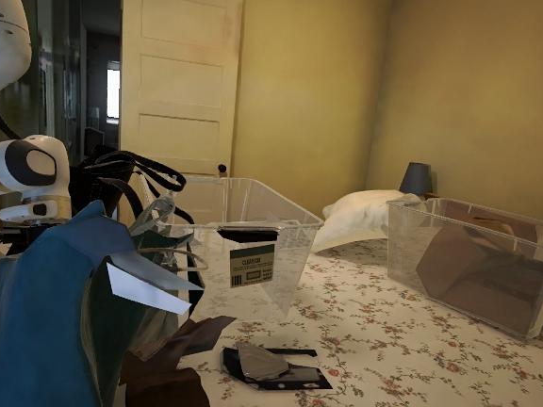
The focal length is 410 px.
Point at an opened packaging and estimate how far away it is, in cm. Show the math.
Pixel: (253, 361)
Edges: (219, 362), (323, 374)
Size in the image = √((323 − 219)² + (374 − 362)²) = 105 px
Physical size ≈ 20.8 cm
Depth = focal length × physical size ÷ size in the image = 410 × 20.8 ÷ 105 = 81.2 cm
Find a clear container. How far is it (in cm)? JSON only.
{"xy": [511, 292], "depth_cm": 104.2}
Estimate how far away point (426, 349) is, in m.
0.965
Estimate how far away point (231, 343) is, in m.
0.889
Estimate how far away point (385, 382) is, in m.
0.818
